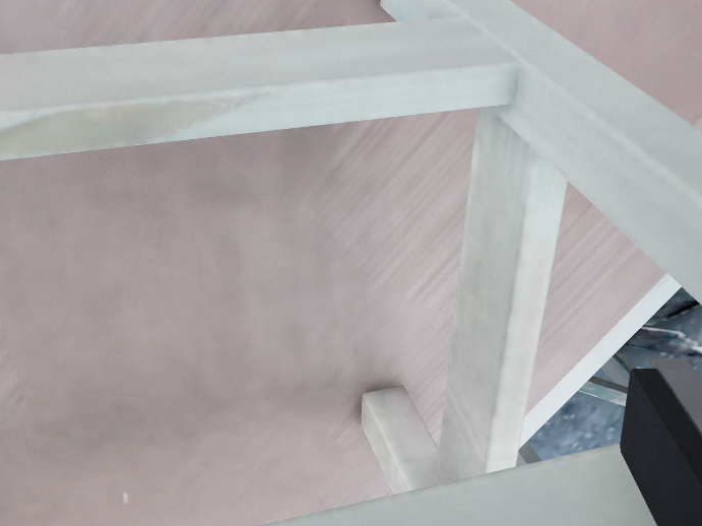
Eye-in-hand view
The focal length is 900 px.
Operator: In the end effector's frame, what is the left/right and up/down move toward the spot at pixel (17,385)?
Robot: Left by 176 millimetres / down by 194 millimetres.
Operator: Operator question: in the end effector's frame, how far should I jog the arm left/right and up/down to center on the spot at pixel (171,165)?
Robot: Left by 83 millimetres / down by 69 millimetres.
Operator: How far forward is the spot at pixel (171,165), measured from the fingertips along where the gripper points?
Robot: 347 millimetres.
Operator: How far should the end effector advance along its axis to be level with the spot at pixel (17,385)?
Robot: 339 millimetres.
